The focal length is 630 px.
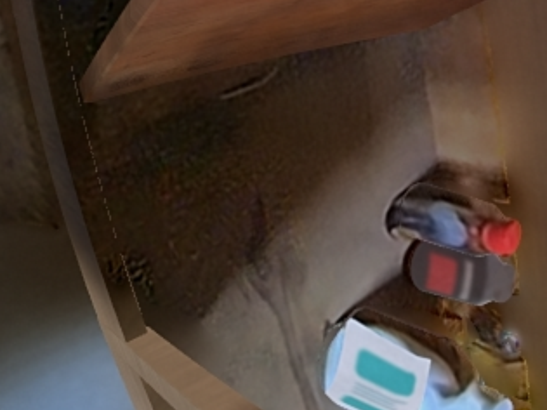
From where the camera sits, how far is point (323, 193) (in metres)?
0.667

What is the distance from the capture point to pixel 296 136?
2.100ft

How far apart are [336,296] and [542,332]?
263 mm

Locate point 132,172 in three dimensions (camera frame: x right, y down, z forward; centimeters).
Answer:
(-12.7, -2.8, 55.3)

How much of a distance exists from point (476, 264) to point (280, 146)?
0.253 m

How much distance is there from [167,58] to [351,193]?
29.6cm

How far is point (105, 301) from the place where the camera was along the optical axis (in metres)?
0.563

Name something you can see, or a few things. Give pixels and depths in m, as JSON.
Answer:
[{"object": "white plastic bottle", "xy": [363, 372], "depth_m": 0.622}]

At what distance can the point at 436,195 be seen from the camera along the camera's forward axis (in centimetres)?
68.8

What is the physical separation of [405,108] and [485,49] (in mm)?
119

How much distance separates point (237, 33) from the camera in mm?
463

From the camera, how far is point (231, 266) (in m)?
0.617

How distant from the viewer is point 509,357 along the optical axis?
2.512 feet

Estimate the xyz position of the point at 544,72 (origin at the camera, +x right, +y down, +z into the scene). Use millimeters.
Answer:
(273, -140, 588)

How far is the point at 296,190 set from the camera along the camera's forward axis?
0.648m
